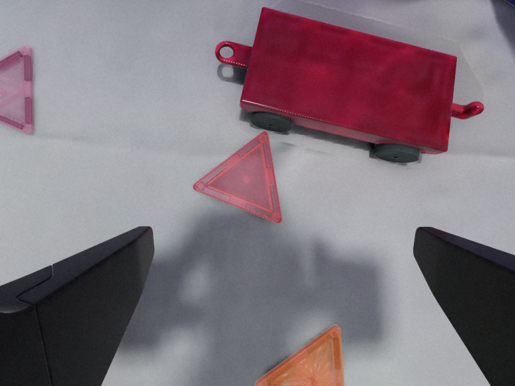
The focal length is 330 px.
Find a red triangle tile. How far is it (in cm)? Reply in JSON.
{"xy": [253, 191], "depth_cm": 25.0}
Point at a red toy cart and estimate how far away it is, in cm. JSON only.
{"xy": [287, 53], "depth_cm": 23.4}
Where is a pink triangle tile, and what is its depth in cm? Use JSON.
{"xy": [8, 86], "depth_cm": 24.7}
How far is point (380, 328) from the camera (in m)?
0.246
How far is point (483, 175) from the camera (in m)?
0.276
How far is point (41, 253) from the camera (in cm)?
23.4
